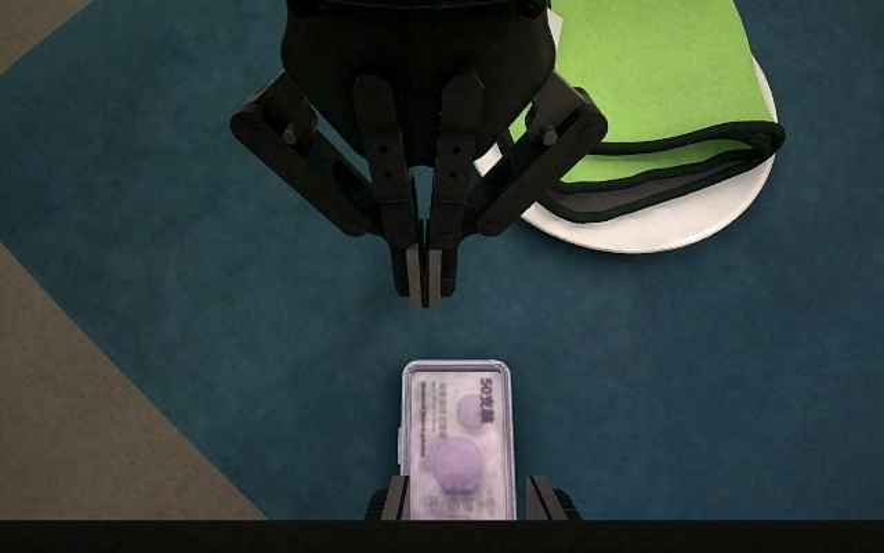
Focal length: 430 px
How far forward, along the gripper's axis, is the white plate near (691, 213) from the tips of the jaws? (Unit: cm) 9.5 cm
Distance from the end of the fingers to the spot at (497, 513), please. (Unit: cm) 5.1 cm
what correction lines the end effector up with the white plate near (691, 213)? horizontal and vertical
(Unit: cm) Right 14.1 cm and up 12.6 cm
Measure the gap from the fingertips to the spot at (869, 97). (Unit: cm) 38.5 cm
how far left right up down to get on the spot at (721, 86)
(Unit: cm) Right 15.5 cm and up 20.0 cm
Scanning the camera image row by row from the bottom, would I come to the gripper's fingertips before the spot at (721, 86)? Yes
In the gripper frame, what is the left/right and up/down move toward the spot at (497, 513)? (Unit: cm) Right 1.7 cm and down 2.7 cm
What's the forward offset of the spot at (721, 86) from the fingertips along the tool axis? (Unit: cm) 8.8 cm
